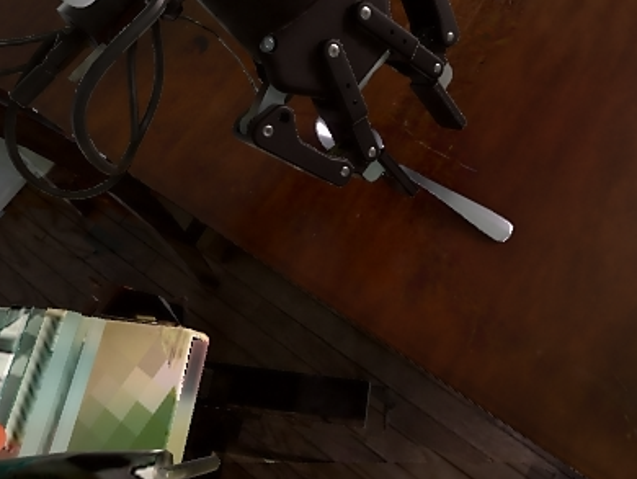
the spot at column 539, row 36 z distance from camera	0.37m.
the spot at column 265, row 211 distance from viewpoint	0.38m.
the spot at column 294, row 43 vs the spot at column 601, row 179 closest	The spot at column 294, row 43.
Euclidean the spot at column 265, row 211–the silver spoon @ column 485, row 221	0.16m.
the silver spoon @ column 485, row 221 distance from viewpoint	0.33m.
